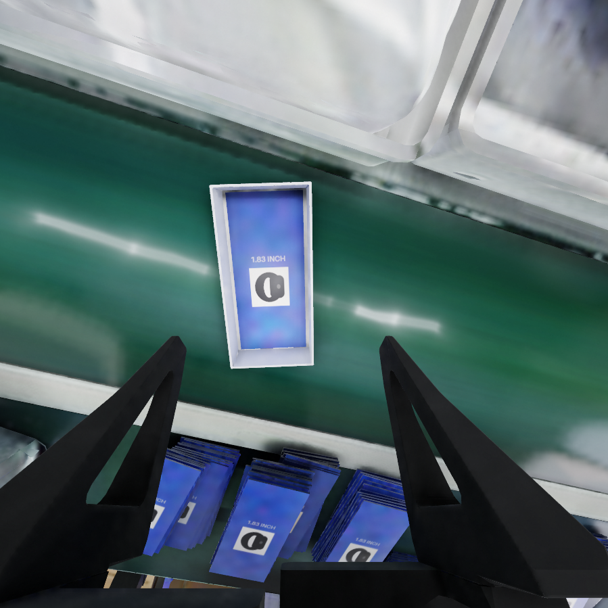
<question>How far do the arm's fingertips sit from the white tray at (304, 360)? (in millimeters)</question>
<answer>96 millimetres</answer>
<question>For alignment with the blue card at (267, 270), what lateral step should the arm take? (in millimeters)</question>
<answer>left 16 millimetres</answer>
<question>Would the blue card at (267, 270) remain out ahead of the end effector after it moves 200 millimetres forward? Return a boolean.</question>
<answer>false</answer>
